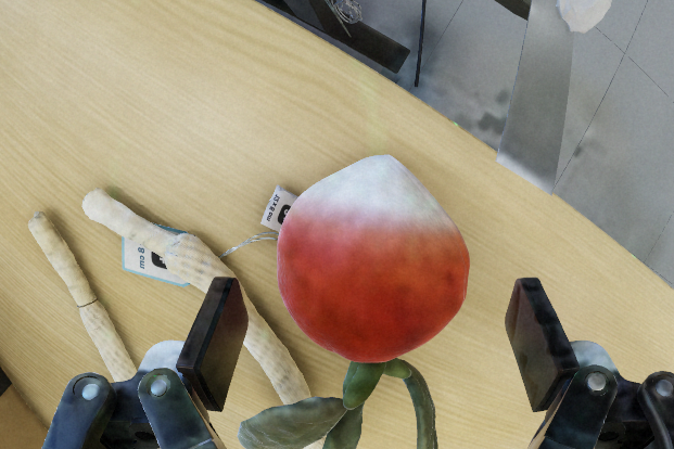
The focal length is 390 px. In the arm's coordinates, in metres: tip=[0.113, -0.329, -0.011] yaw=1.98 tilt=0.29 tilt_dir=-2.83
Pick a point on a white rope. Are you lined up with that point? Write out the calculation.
White rope: at (198, 258)
Spot straight below the gripper: (371, 218)
Gap right in the image ≈ -0.085 m
Gap up in the image ≈ -0.018 m
Image right, in the arm's axes = (cos(yaw), sin(yaw)) = (cos(1.98), sin(1.98)) = (-0.398, 0.917)
Image up, in the arm's axes = (-sin(yaw), cos(yaw)) = (-0.917, -0.398)
Move = gap right * image right + gap up * image up = -0.085 * (-0.398, 0.917) + (-0.018) * (-0.917, -0.398) = (0.050, -0.071) m
New position = tip + move = (0.113, -0.329) + (0.050, -0.071) = (0.163, -0.400) m
Distance to move = sqrt(0.050^2 + (-0.071)^2) = 0.087 m
Lined up (within 0.02 m)? 0.087 >= 0.02, so no
